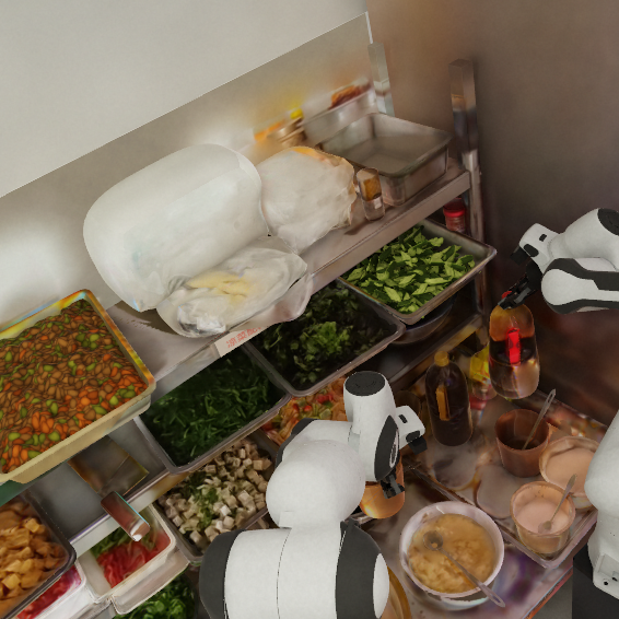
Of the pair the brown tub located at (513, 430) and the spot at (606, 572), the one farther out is the brown tub located at (513, 430).
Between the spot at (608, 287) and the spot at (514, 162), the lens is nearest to the spot at (608, 287).
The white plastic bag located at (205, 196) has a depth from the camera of 1.3 m.
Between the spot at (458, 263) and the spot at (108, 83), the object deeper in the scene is the spot at (458, 263).
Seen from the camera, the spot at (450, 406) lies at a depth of 1.7 m.
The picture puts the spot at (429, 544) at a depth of 1.6 m.
